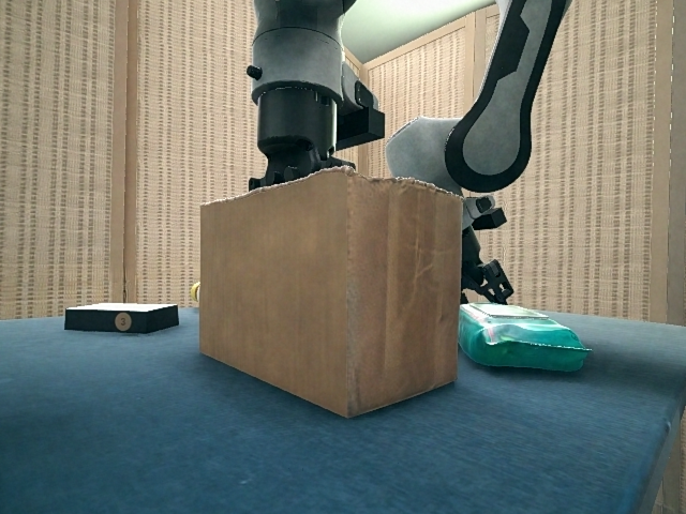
Let me know the depth of the cardboard box seen at (306, 274). Use cm. Number only.
=> 26.6
Let me know the depth of the wet wipes pack seen at (535, 334). Use cm. Number only.
=> 35.7
What's the camera's distance to the spot at (205, 319)? Use cm. Number only.
=> 38.2
